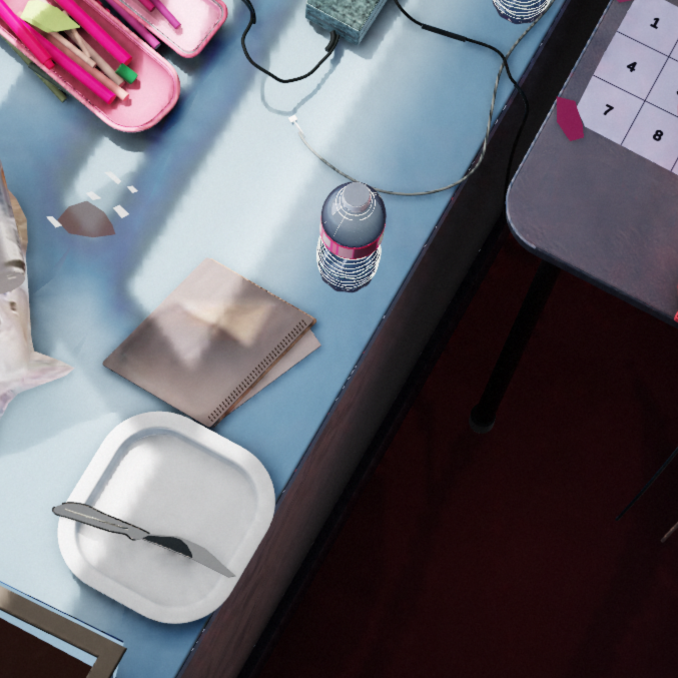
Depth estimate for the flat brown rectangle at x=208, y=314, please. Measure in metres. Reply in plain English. That's 3.13 metres.
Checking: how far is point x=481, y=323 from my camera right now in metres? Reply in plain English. 3.87 metres.
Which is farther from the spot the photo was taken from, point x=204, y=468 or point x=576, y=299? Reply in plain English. Point x=576, y=299 is deeper.
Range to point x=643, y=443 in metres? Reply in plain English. Roughly 3.82 metres.
